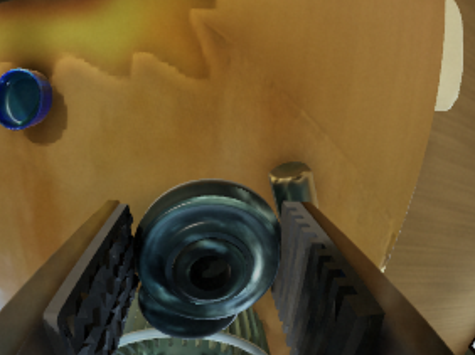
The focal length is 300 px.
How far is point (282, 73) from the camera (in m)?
0.17
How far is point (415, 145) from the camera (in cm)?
18.7
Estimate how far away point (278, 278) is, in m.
0.07
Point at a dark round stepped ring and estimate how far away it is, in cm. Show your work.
Pixel: (184, 285)
Endpoints: (134, 259), (279, 259)
Apparent span = 279 − 134 = 145 px
Actual span ≈ 3.1 cm
Distance from the camera = focal length × actual span / apparent span = 300 × 3.1 / 145 = 6.4 cm
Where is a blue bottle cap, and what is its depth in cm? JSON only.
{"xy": [19, 103], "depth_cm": 16.3}
